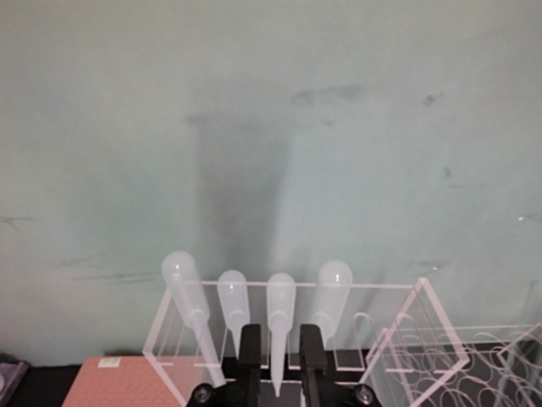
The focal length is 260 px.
If I'm looking through this camera, how far away is the long plastic dropper at <196, 309> in meters? No need to be exact. Digits only. Answer: 0.13
At what distance from the camera does the short plastic dropper at <276, 318> appear in meters? No need to be exact. Digits only. Answer: 0.12
depth check: point <352, 157> vs point <4, 377>, which is farther Answer: point <4, 377>
Figure out whether point <433, 141> or point <450, 192> is nearer the camera. Answer: point <433, 141>
Which is closer to where the photo was taken from, point <312, 241> or point <434, 0>? Answer: point <434, 0>
Compute the depth of point <290, 372> in camera coordinates. (in meters) No need to be exact. Digits only. Answer: 0.28
